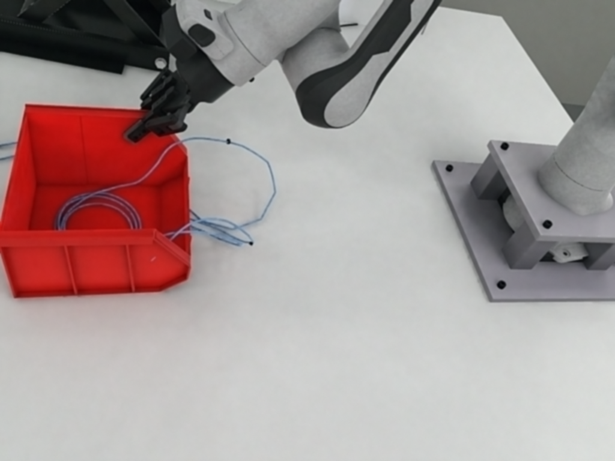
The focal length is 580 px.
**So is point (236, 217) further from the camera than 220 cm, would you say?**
No.

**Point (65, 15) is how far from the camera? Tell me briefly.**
Its depth is about 113.5 cm.

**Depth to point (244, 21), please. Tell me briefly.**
It's about 71.7 cm away.

